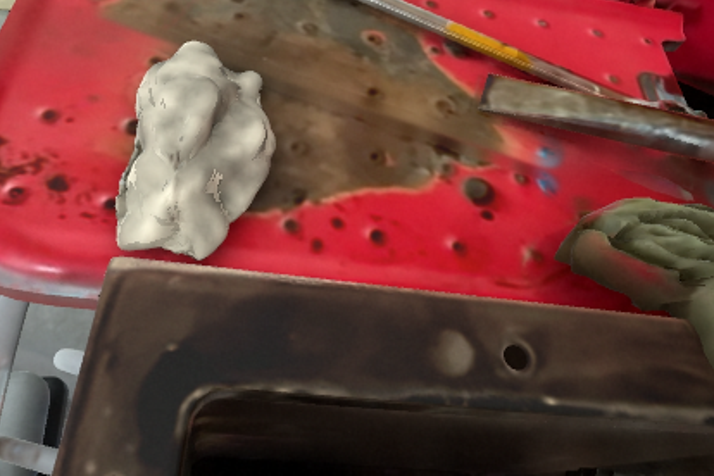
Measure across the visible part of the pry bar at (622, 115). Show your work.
Real size ~ 2.3 cm
Edges: (617, 141), (625, 101)
Size in pixels = sqrt((625 - 617)**2 + (141 - 101)**2) = 41 px
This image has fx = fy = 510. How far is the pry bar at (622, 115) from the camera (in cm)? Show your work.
Depth = focal length * real size / size in pixels = 510 * 2.3 / 41 = 28.6 cm
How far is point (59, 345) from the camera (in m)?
0.972
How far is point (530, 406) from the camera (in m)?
0.156
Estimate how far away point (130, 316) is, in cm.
14.9
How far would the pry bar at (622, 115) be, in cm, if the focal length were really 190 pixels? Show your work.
Depth = focal length * real size / size in pixels = 190 * 2.3 / 41 = 10.7 cm
